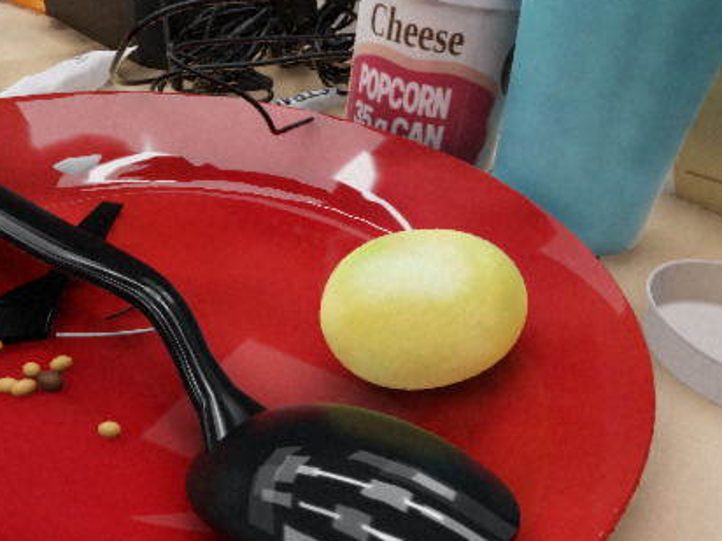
Compute the depth of the yellow lemon near 447,300 in camera coordinates.
7in

distance the black serving spoon near 319,485 and the black utensil near 30,319
4in

How far would I have to move to get from the shallow round container near 717,307 to the yellow lemon near 447,300 in a straight line?
6in

Which one is farther, camera-wise: the shallow round container near 717,307 or the black utensil near 30,319?
the shallow round container

Which object lies further away from the lens, point 375,259 or the black serving spoon near 319,485?
point 375,259

Which one's nearer, point 235,235 or point 20,28?
point 235,235

Between point 20,28 and point 417,81, what's the distance?
11in

